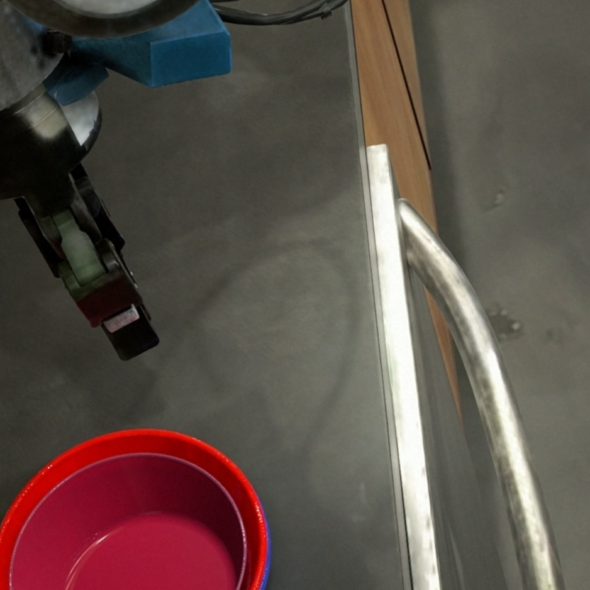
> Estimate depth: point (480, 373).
About 1.34 metres.
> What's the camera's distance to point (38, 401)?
1.29 metres or so.
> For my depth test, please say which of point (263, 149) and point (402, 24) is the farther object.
Point (402, 24) is deeper.
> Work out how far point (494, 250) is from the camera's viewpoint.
Approximately 2.28 metres.
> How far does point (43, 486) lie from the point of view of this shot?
1.21 metres.
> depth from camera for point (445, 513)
I'd estimate 1.36 metres.
